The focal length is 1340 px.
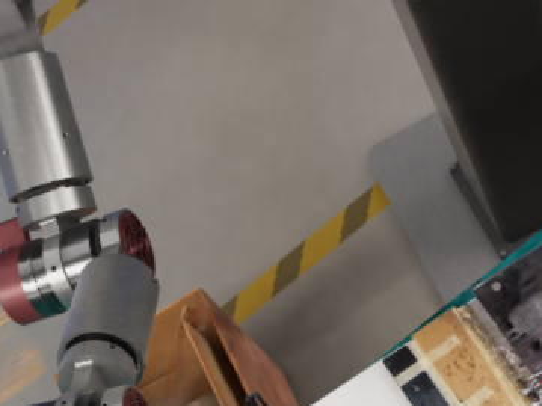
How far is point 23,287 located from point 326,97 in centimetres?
130.8

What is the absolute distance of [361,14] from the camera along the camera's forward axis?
2506 millimetres

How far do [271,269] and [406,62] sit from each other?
17.76 inches

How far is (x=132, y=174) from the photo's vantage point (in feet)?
8.26

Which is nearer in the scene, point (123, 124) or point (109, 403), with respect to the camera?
point (109, 403)

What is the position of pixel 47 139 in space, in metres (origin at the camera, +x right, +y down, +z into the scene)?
(-0.204, -0.058, 1.223)

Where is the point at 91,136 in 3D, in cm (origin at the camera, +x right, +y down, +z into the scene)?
(-34.6, -12.8, 258.0)

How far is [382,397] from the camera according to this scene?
1378 millimetres

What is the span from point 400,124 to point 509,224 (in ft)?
1.14

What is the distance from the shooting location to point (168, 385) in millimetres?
2113

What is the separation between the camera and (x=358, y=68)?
246.1cm

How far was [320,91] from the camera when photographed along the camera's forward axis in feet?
8.09

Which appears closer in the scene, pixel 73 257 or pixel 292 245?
pixel 73 257

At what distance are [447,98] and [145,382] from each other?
665mm

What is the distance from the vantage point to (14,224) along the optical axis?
4.130ft

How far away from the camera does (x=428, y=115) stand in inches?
93.67

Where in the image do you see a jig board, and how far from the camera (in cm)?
(479, 353), 135.4 cm

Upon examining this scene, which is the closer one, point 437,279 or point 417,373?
point 417,373
